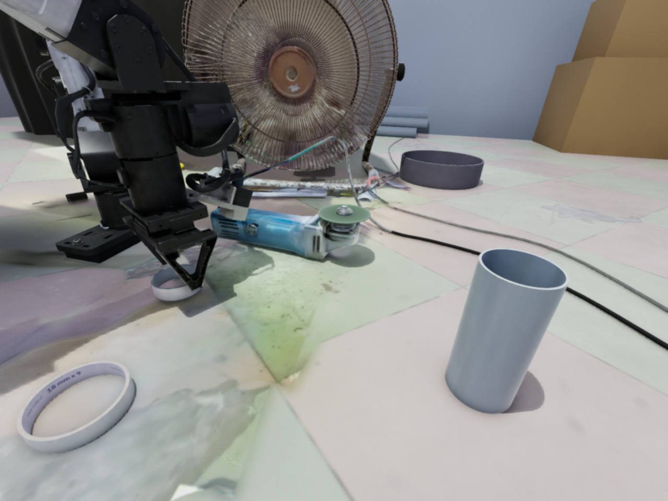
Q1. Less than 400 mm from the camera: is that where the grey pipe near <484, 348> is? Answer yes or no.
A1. Yes.

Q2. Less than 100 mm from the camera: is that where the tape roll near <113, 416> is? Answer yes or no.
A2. No.

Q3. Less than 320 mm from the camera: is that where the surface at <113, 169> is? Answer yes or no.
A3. No.

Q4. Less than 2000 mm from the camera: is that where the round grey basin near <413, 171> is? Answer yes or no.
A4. Yes.

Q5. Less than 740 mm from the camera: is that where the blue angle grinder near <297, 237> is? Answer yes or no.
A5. Yes.

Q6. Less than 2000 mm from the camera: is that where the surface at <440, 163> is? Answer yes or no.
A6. Yes.

